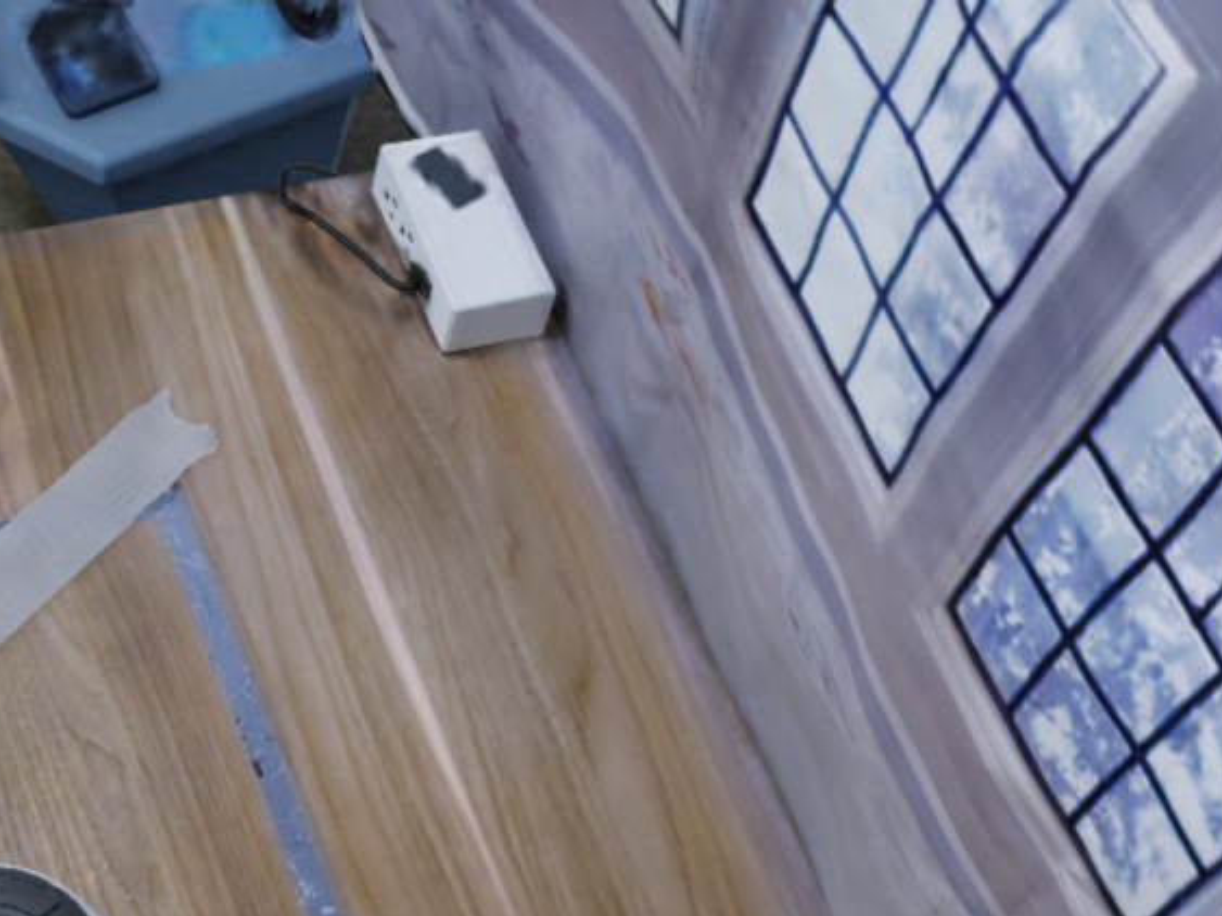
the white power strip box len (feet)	0.5
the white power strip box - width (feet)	0.3
